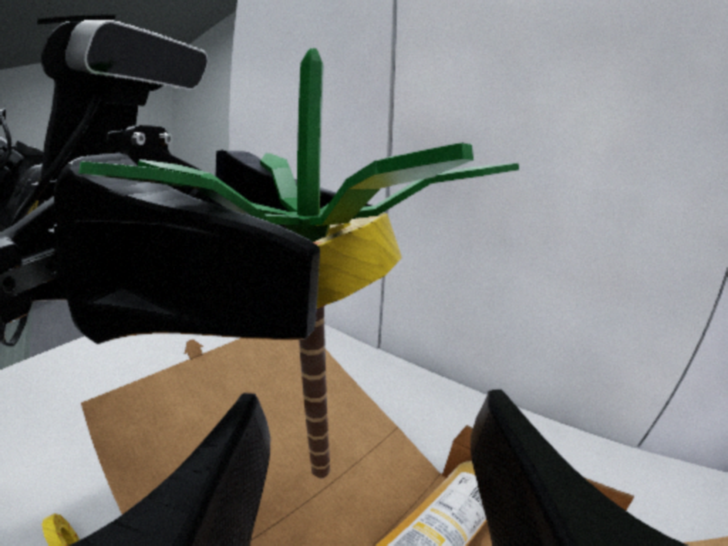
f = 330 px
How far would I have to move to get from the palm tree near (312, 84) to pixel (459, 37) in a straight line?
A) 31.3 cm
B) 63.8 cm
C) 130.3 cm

A

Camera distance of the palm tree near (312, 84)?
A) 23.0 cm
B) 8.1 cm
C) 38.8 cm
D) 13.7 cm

B

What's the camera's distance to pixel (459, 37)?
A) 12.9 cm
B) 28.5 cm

B

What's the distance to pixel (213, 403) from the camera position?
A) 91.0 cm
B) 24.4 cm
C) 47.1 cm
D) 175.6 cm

B

